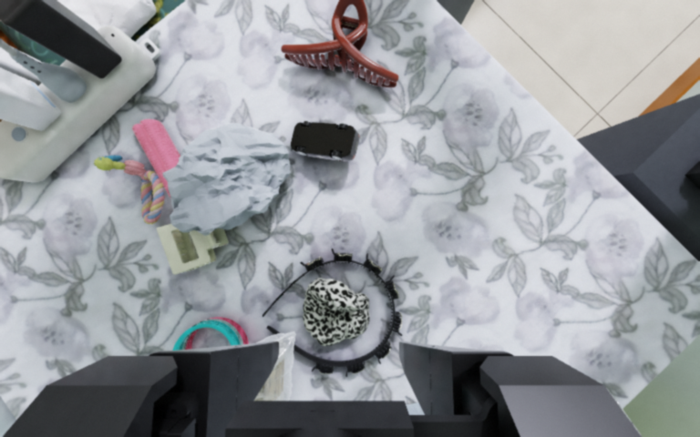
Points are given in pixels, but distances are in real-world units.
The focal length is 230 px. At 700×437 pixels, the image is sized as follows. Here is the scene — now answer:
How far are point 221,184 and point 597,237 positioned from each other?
39.0 centimetres

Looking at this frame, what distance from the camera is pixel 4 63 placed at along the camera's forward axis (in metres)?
0.211

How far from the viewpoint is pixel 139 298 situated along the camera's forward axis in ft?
0.832

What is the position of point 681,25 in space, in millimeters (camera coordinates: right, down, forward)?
(1176, -684, 802)

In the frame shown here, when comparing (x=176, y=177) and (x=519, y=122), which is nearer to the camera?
(x=176, y=177)

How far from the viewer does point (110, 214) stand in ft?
0.838

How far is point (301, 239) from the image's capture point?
252mm

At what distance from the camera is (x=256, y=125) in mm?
255

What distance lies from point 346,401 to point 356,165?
0.217 metres

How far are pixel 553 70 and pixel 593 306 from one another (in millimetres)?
960

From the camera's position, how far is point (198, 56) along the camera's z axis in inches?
10.11

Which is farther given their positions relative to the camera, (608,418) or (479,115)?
(479,115)

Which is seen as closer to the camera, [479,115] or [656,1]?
[479,115]

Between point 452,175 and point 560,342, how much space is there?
21.6 centimetres

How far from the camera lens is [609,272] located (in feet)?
0.808

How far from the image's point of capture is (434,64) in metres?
0.253

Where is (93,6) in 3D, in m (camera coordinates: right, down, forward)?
(-0.333, -0.275, 0.293)
